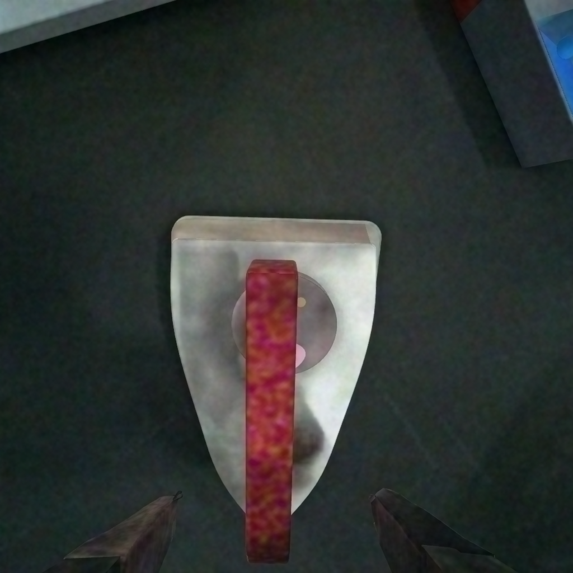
sideways offset the spot at x=272, y=78 vs gripper -> 0.2 centimeters left
sideways move needed to align with the spot at x=431, y=2? -> 5.4 centimeters right
End effector frame, image vertical: up or down toward the spot at x=431, y=2? -> Up
How far do I need to slide sideways to line up with the spot at x=475, y=477? -> 9.1 centimeters right
Would the spot at x=272, y=78 remain out ahead of the end effector after it moves 2 centimeters forward? Reply YES or NO. -> YES
How far ahead along the tool axis is the spot at x=475, y=477 from the TCP? -> Roughly 5.6 centimeters
